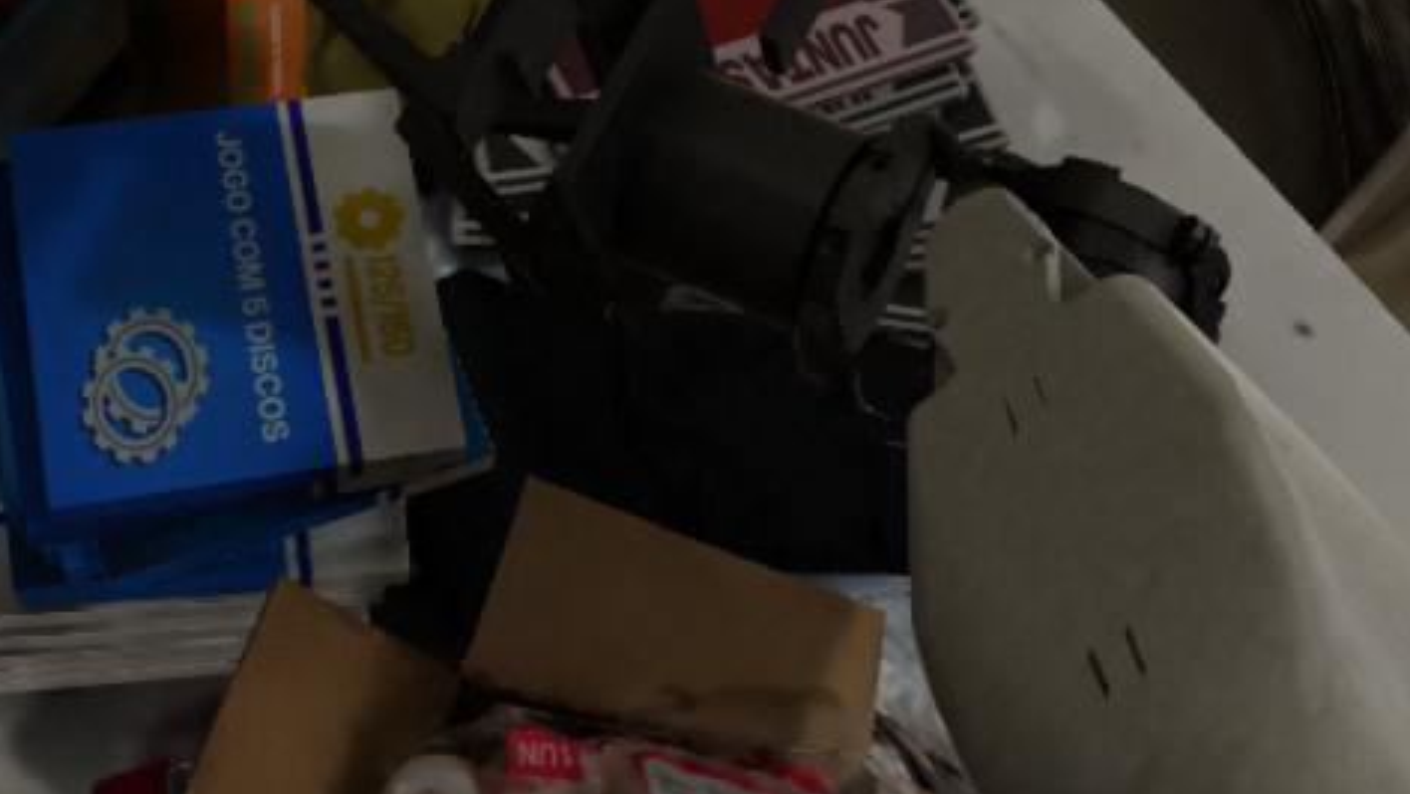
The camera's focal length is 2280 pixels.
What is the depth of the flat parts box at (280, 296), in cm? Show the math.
Physical size ≈ 12.3 cm
Edges: (27, 328), (432, 277)
Apparent size = √((432 - 27)² + (328 - 277)²) = 408 px
Distance = focal length × physical size / apparent size = 2280 × 12.3 / 408 = 68.7 cm
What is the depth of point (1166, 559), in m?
0.459
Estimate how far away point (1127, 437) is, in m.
0.484
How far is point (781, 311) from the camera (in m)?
0.594
